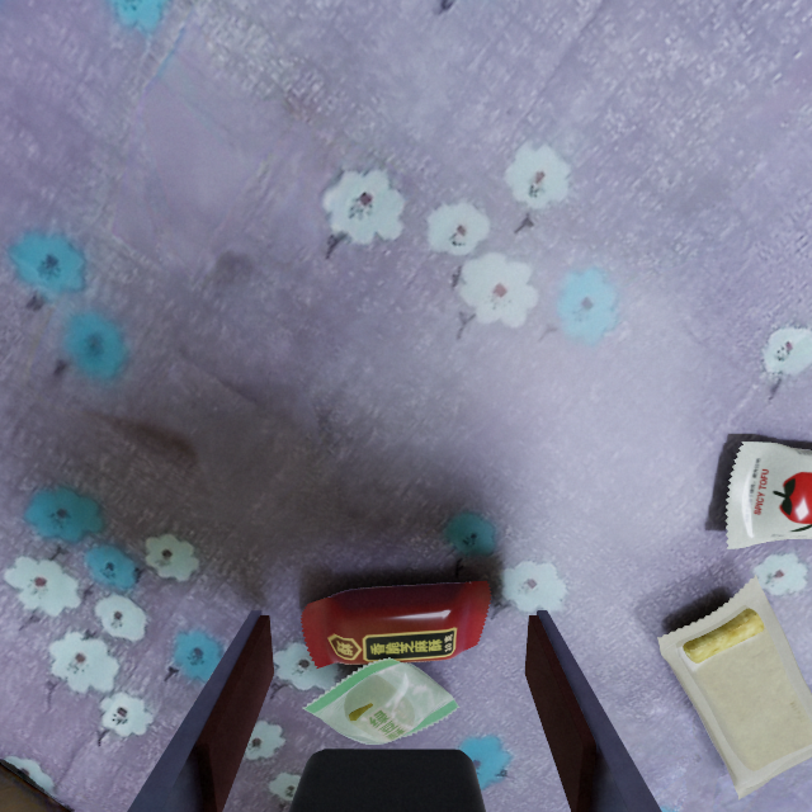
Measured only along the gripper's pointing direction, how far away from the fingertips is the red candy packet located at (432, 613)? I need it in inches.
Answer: 0.3 in
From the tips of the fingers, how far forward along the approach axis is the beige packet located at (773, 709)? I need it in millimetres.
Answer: 8 mm
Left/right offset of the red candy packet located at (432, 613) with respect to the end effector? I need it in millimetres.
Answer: Right: 11 mm
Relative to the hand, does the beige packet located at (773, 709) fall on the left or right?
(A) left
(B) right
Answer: (B) right
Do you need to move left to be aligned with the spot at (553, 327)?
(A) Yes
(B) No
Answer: (B) No
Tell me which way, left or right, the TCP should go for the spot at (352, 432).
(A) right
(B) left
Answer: (B) left
